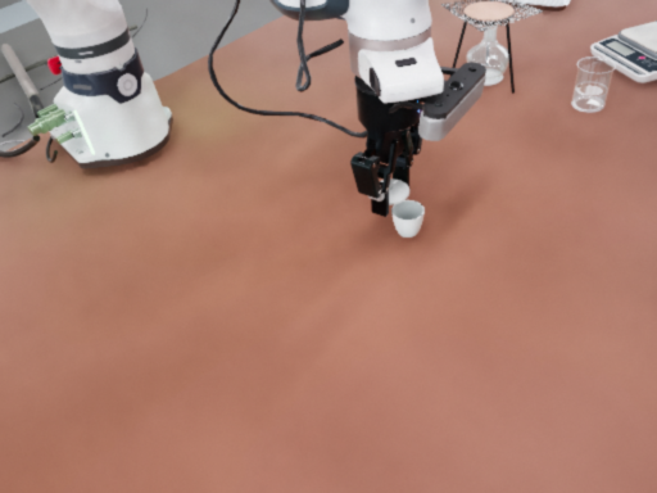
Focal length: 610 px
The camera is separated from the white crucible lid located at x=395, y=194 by 77.7 cm.
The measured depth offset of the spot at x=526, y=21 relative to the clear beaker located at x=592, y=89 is 31.8 cm.
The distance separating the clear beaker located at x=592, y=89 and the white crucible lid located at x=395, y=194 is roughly 42.7 cm.
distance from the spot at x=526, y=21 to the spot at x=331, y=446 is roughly 105.1 cm
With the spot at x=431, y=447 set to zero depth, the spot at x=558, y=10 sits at 72.4 cm.
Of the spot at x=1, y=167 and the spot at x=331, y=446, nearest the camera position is the spot at x=331, y=446.
